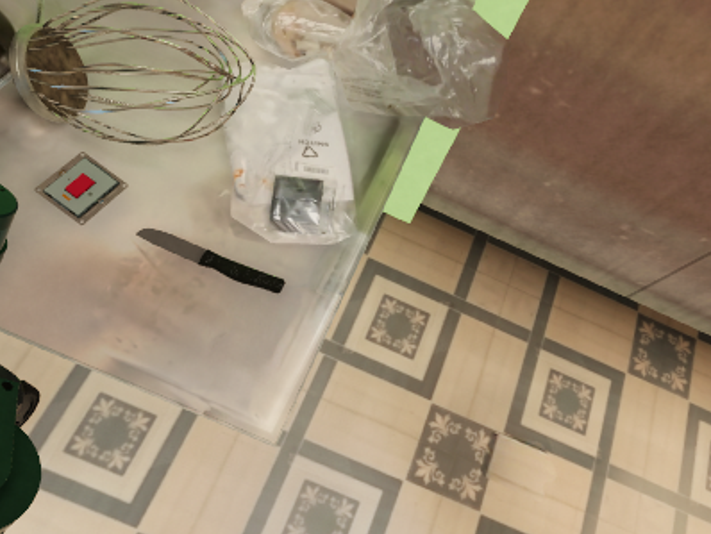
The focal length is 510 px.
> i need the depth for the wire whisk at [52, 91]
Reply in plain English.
Somewhere near 73.5 cm.
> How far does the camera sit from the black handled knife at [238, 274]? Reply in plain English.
It's about 72.3 cm away.
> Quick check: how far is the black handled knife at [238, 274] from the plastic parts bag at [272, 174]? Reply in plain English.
Approximately 17.4 cm.
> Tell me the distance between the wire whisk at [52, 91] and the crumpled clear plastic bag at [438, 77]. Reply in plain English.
It comes to 55.0 cm.
